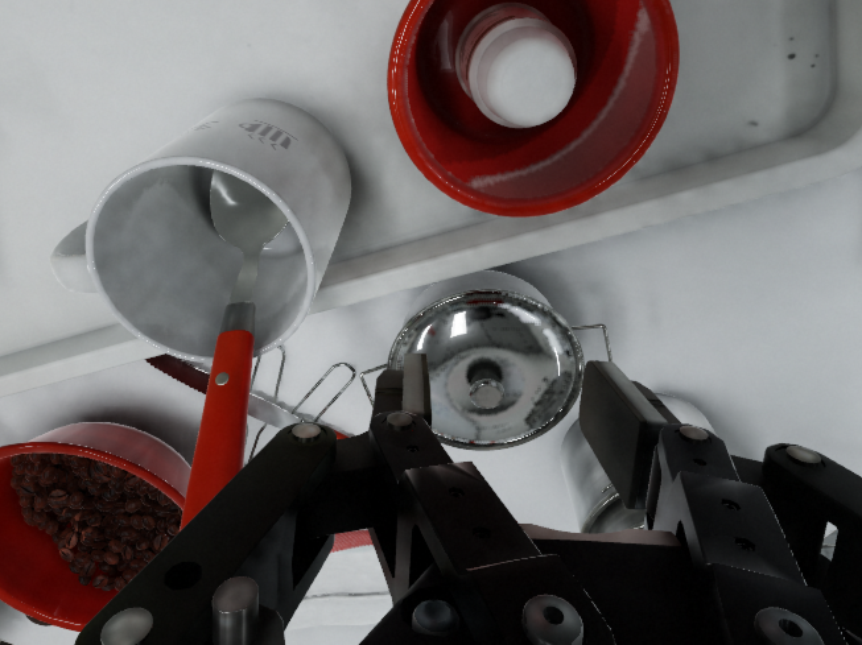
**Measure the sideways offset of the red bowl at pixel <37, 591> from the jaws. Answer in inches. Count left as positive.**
10.4

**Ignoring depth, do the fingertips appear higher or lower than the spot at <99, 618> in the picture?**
higher

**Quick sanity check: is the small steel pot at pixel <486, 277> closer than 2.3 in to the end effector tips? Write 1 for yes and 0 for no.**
0

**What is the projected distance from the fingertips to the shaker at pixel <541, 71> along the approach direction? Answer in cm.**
4.7

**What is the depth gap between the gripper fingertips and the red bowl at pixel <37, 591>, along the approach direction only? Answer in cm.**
15.6

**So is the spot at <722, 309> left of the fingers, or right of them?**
right

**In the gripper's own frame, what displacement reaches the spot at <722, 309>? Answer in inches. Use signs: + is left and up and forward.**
[-5.6, -1.0, 5.7]

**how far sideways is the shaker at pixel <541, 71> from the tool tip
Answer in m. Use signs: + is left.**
-0.017

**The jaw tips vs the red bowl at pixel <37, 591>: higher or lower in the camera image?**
higher

